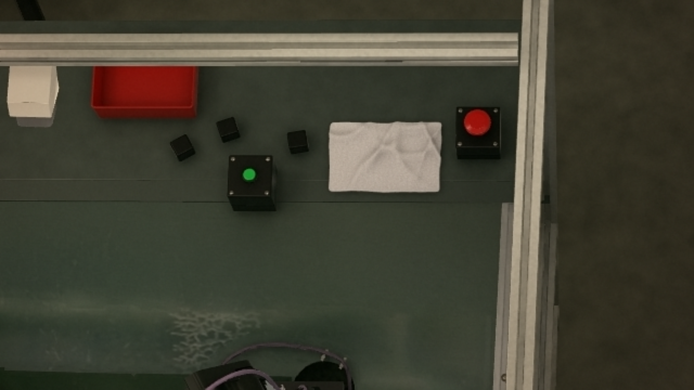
estimated depth of the rag at [355, 167] (meters) = 4.0
camera range to the small black cube at [228, 129] (meters) = 4.0
the red push button at [479, 140] distance from lens (meters) = 4.0
camera range to the green button box at [251, 189] (meters) = 4.0
depth excess of the spot at pixel [101, 259] over the spot at pixel [144, 53] (meters) = 1.0
the spot at pixel [129, 180] camera range (meters) = 4.1
